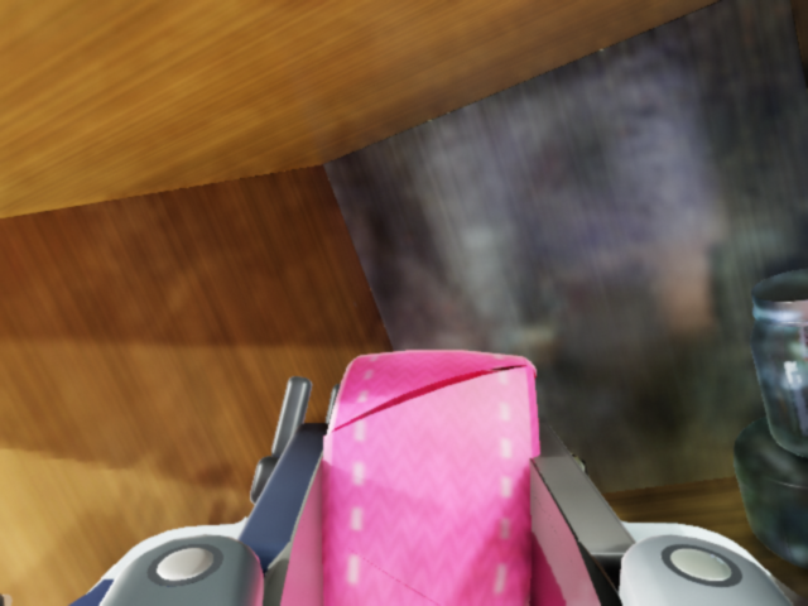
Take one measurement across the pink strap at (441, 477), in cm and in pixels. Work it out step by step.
Physical size ≈ 2.8 cm
Edges: (322, 477), (529, 477)
Size in the image = 529 - 322 = 207 px
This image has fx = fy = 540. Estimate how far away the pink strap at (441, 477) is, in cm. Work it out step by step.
Depth = focal length × physical size / size in the image = 540 × 2.8 / 207 = 7.3 cm
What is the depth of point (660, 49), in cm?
36.1
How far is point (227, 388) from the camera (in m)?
0.278
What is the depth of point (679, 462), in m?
0.443
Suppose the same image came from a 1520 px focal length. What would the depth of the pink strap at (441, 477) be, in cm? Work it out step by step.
Depth = focal length × physical size / size in the image = 1520 × 2.8 / 207 = 20.6 cm
